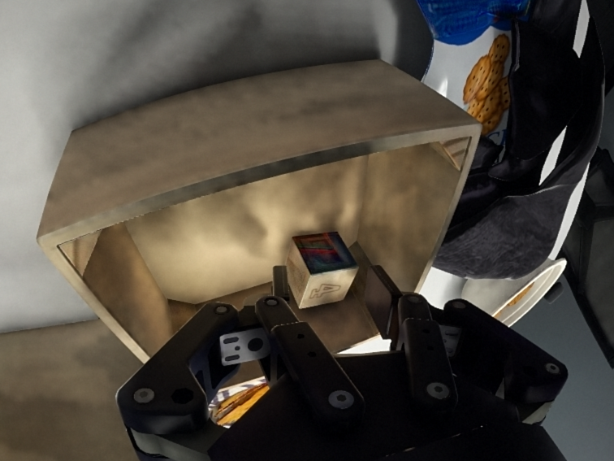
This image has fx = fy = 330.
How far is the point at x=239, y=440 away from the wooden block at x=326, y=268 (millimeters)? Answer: 114 millimeters
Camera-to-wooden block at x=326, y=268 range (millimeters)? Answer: 171 millimeters
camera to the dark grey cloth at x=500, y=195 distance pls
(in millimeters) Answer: 171 millimeters
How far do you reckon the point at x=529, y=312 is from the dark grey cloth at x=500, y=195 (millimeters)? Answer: 1747 millimeters
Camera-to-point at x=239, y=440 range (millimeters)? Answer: 62 millimeters
